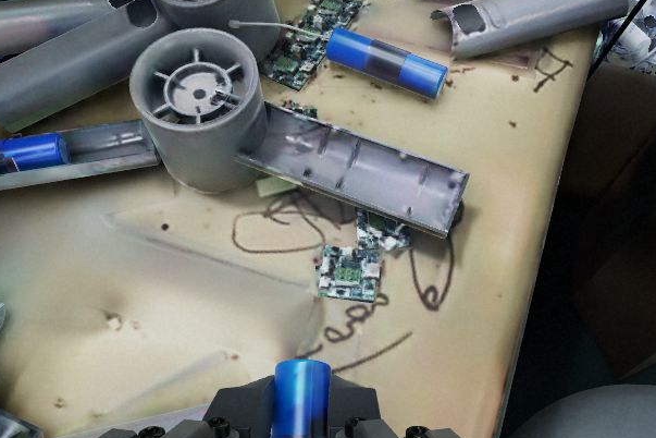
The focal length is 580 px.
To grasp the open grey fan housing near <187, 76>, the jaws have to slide left.
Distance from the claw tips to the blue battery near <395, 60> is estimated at 17.8 cm.
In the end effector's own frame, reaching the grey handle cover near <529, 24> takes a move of 11.4 cm right, 15.2 cm up and 12.9 cm forward.
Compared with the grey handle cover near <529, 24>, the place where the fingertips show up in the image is lower.
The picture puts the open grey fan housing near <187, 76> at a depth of 26.6 cm.
